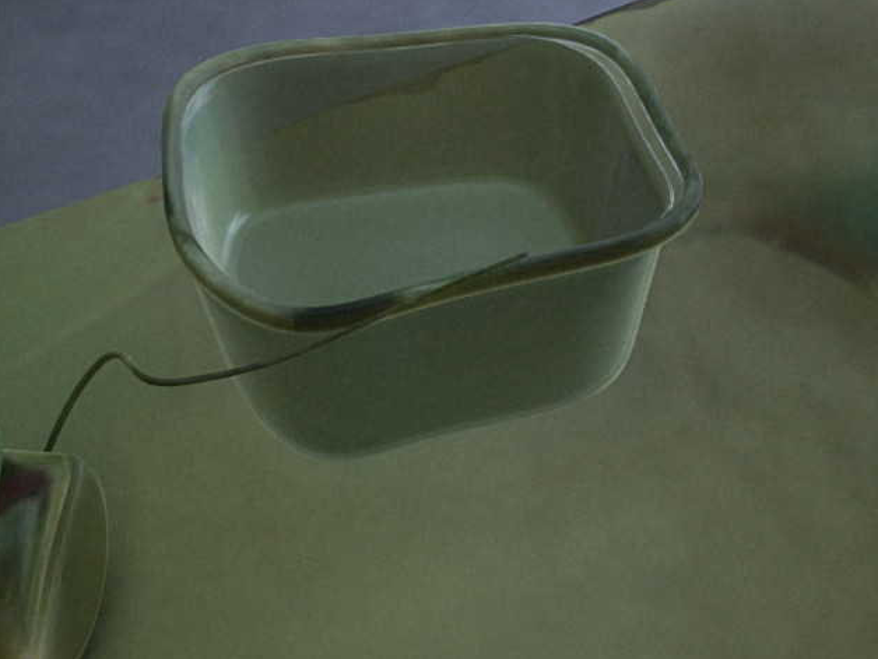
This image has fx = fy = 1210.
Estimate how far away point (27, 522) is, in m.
0.278
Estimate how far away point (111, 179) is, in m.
1.589
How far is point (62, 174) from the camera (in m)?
1.596
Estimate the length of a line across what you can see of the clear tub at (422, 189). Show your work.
True span ~ 14.5 cm
Opposite edges: (193, 280), (691, 157)
Span in the image = sqrt((691 - 193)**2 + (280 - 157)**2) = 513 px
